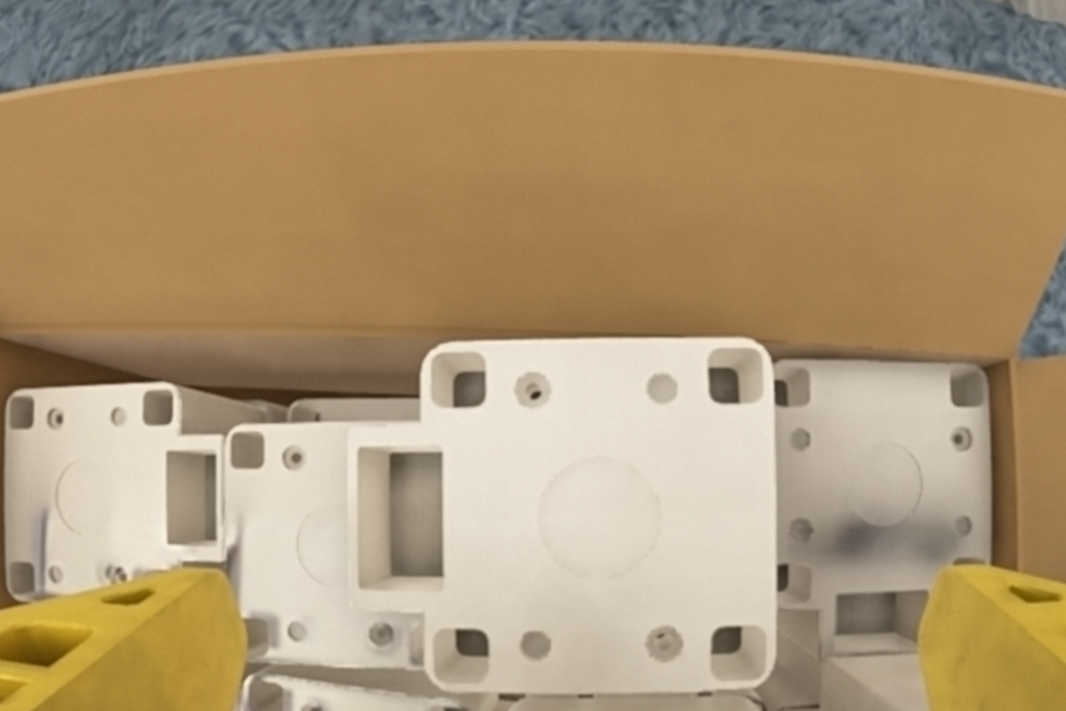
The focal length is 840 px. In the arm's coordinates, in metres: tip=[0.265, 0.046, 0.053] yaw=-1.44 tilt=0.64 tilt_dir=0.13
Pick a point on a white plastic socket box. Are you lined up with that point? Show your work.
White plastic socket box: pixel (553, 563)
Where the gripper would land, going straight down: (583, 576)
Offset right in the picture ≈ -0.006 m
Offset up in the picture ≈ 0.003 m
Picture right, in the arm's axes = (cos(yaw), sin(yaw)) = (cos(-1.44), sin(-1.44)) = (0.130, -0.991)
Picture up, in the arm's axes = (-sin(yaw), cos(yaw)) = (0.991, 0.130)
Move = offset right × picture right + offset up × picture up = -0.006 × (0.130, -0.991) + 0.003 × (0.991, 0.130) = (0.002, 0.006) m
Goal = tip + move = (0.265, 0.046) + (0.002, 0.006) = (0.267, 0.052) m
Distance to move = √(0.002² + 0.006²) = 0.006 m
Lined up (within 0.02 m)? 0.006 < 0.02, so yes
